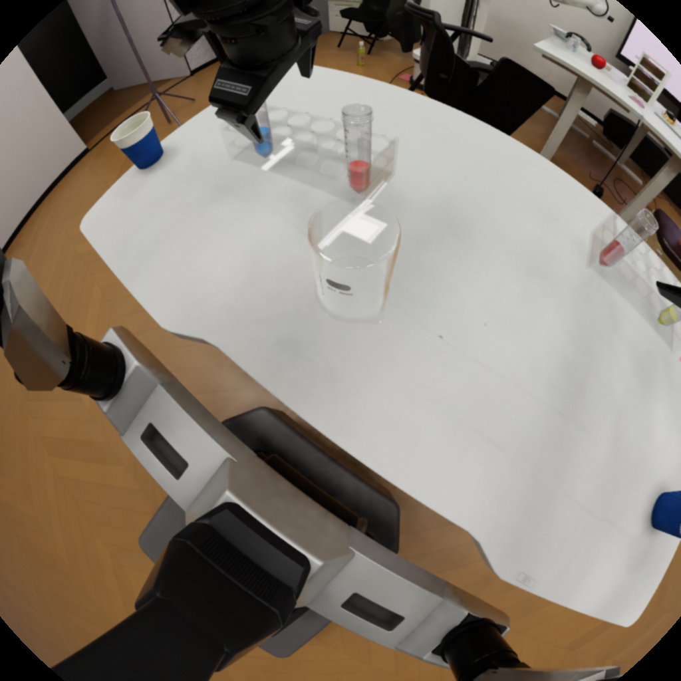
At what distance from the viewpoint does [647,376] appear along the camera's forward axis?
262mm

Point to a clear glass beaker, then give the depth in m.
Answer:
[362,281], 0.218 m

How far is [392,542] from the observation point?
57.0 cm

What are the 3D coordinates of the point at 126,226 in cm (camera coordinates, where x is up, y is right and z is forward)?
(17.0, -32.1, 35.0)

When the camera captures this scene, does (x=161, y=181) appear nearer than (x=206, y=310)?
No

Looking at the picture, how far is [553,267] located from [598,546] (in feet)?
1.176

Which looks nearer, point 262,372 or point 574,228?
point 262,372

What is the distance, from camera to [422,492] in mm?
245

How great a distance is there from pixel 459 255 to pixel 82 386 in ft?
1.614

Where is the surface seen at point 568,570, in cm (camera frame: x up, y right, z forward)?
(-26.4, 26.1, 20.2)

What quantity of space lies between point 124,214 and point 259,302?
0.301m

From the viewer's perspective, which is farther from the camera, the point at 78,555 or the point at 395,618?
the point at 78,555

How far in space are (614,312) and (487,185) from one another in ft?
0.824

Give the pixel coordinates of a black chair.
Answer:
(483, 96)

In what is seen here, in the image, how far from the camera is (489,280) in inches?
11.99

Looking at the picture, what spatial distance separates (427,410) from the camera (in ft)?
0.877

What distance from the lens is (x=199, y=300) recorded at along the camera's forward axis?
307mm

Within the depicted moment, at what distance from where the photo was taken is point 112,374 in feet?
1.103

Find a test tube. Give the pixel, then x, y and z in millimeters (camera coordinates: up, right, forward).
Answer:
(358, 151), at (190, 18, 264)

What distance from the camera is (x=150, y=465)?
1.173 feet
